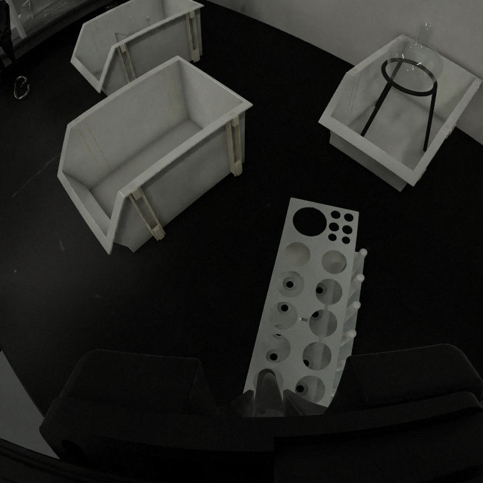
Prompt: Starting from the current fingertip position, how should the arm move in the gripper frame to reach the white bin seen at 153,149? Reply in plain English.
Response: Estimate: 16.1 centimeters to the left, 6.1 centimeters up and 36.9 centimeters forward.

Prompt: Looking at the image, how far left or right of the fingertips is the black tripod stand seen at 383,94? Tell me briefly.
Response: Should be 15.4 centimeters to the right.

Prompt: From where this photo was taken, how far away is the black tripod stand? Tell me briefly.
Response: It's 40.1 centimeters away.

Prompt: To get the tool pointing straight at the clear glass flask, which way do I go and by how much? Tell me briefly.
Response: It needs 18.7 centimeters to the right and 17.0 centimeters up.

Prompt: how far up or down should you move the gripper, in its own frame, to line up on the black tripod stand? Tell me briefly.
Response: Approximately 13.6 centimeters up.

Prompt: How far across, left or right, is the white test tube rack seen at 324,358 from the jaws? Tell me briefly.
Response: My estimate is 5.9 centimeters to the right.

